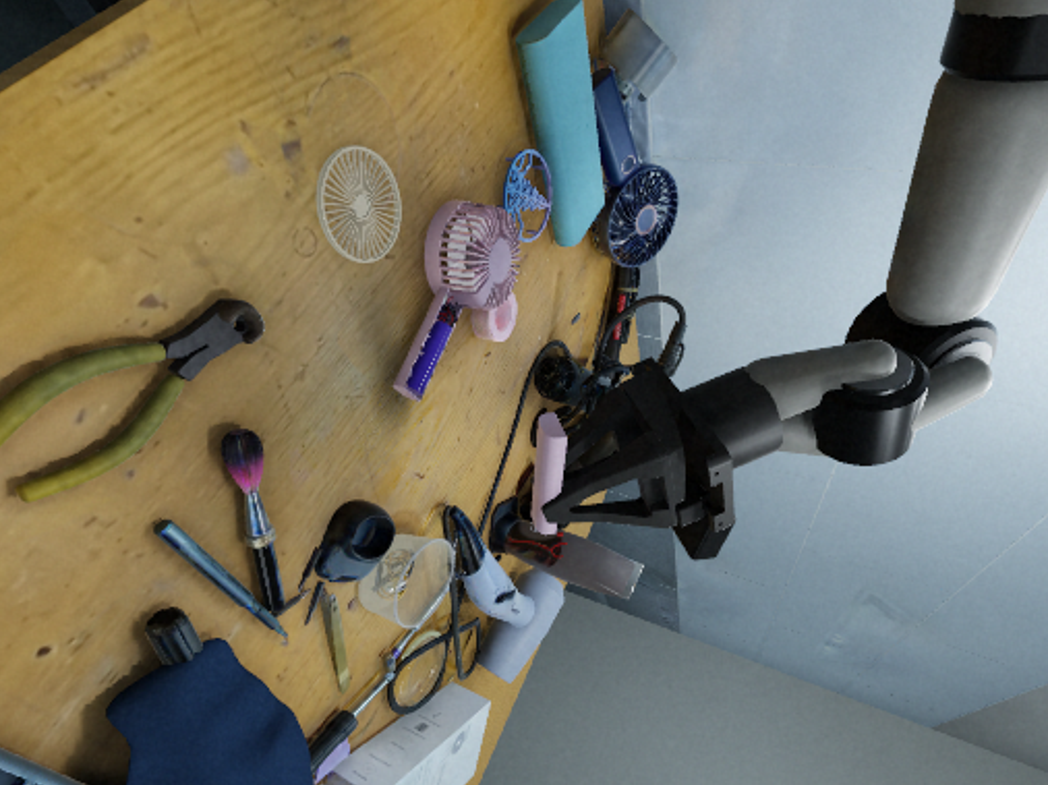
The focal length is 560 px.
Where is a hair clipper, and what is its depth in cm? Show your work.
Pixel: (601, 568)
Edge pixels: (507, 532), (635, 583)
Apparent size = √((635 - 507)² + (583 - 532)²) = 138 px
Actual size ≈ 13.6 cm
Distance from the camera = focal length · actual size / apparent size = 560 · 13.6 / 138 = 55.2 cm
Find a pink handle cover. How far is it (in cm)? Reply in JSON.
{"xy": [549, 454], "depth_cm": 30.6}
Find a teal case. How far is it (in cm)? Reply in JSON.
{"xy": [576, 154], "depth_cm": 47.8}
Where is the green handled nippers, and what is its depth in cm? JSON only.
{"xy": [193, 338], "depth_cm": 24.2}
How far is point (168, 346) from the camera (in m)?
0.234
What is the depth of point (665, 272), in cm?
77.6
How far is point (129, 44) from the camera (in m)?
0.204
